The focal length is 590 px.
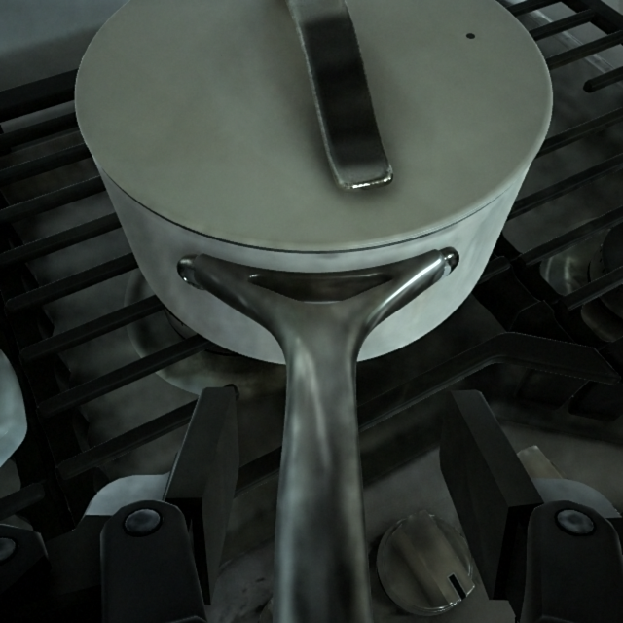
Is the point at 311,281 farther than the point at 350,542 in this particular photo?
Yes

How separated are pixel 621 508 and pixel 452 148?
213 millimetres

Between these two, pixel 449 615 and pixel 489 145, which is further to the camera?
pixel 449 615

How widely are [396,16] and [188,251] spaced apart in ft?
0.49

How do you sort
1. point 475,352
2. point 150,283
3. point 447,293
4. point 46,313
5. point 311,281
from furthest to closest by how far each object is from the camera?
point 46,313 > point 475,352 > point 150,283 > point 447,293 > point 311,281

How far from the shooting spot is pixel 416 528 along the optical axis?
0.834ft

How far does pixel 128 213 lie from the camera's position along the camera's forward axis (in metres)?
0.23

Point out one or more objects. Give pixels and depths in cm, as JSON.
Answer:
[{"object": "hob grate", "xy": [54, 399], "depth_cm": 29.1}, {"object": "saucepan", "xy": [402, 285], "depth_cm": 21.0}, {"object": "hob knob", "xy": [421, 585], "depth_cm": 25.9}]

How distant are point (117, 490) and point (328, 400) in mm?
89

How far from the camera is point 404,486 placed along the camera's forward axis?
311 millimetres

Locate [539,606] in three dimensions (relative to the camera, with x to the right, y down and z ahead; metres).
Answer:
(0.028, 0.036, 0.072)

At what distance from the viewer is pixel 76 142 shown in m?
0.46

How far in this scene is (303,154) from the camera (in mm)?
221

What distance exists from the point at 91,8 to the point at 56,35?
3.5cm

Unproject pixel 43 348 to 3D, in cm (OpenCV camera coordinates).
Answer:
(-14.0, 1.9, 30.7)

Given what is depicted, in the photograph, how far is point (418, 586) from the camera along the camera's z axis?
0.26 meters

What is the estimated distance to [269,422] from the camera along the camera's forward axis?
0.36 meters

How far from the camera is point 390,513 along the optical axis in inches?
11.95
